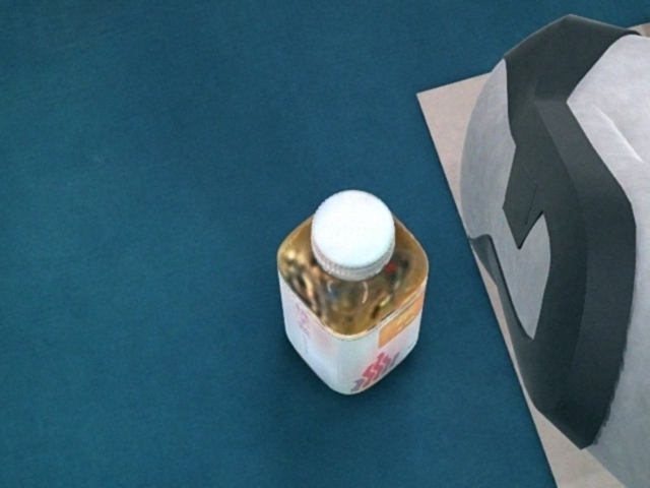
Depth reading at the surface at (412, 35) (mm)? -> 974 millimeters.
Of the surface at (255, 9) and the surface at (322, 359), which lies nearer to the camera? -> The surface at (322, 359).
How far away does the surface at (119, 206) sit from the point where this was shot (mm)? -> 938 millimeters.
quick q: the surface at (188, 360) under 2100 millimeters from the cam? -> Yes.
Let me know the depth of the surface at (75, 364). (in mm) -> 906 millimeters.
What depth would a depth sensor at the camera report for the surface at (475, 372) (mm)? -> 900 millimeters.
